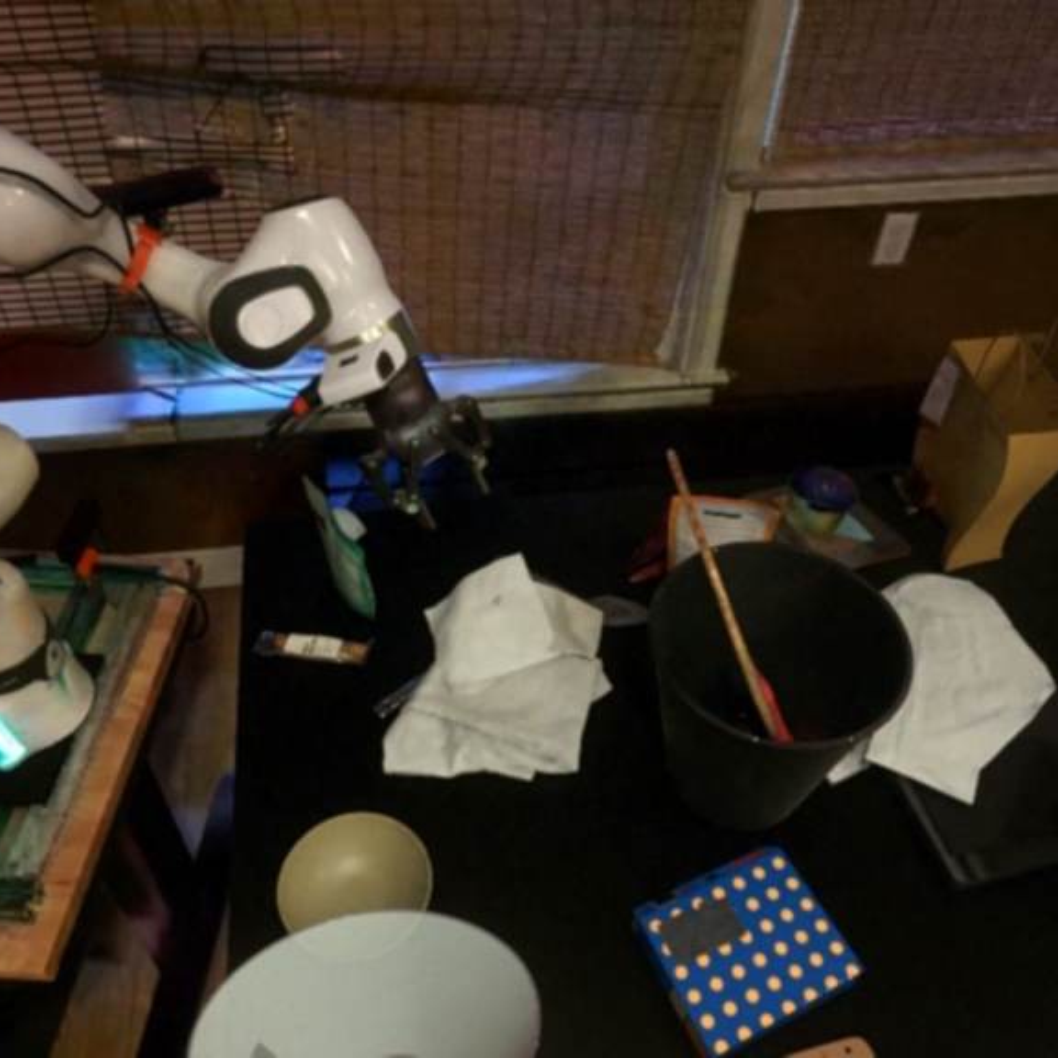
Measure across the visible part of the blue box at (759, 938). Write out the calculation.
Real size ~ 19.5 cm
Opposite edges: (665, 991), (819, 905)
Size in the image = sqrt((819 - 665)**2 + (991 - 905)**2) = 176 px
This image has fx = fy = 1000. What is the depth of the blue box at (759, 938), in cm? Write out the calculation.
Distance from the camera = focal length * real size / size in the image = 1000 * 19.5 / 176 = 110.8 cm
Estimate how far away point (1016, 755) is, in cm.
125.4
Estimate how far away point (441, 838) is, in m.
1.184
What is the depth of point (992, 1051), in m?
1.040
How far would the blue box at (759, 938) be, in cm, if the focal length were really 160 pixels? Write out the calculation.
Distance from the camera = focal length * real size / size in the image = 160 * 19.5 / 176 = 17.7 cm
